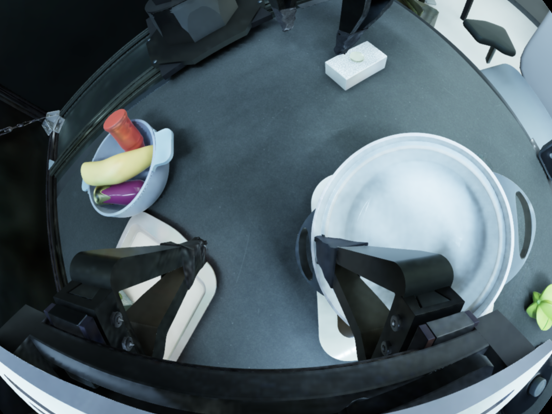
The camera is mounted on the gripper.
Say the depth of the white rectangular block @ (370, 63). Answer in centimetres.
The white rectangular block @ (370, 63) sits about 21.6 cm away.
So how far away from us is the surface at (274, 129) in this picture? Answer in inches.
9.7 in or so.
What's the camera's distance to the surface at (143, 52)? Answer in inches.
About 13.7 in from the camera.
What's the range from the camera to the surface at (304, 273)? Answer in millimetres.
I'd say 149 mm.
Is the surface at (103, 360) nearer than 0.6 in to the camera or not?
No.
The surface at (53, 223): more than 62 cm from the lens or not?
No.
